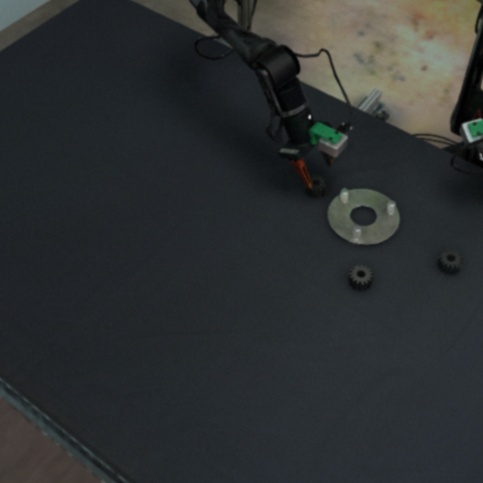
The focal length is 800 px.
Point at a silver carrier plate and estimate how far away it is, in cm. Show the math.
Pixel: (343, 212)
Edges: (327, 217), (399, 217)
Size in the image = 399 − 327 = 72 px
True size ≈ 13.6 cm
Distance = focal length × true size / size in the image = 800 × 13.6 / 72 = 151.1 cm
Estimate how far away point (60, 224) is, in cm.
152.4
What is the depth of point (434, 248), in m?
1.484
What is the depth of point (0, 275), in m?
1.444
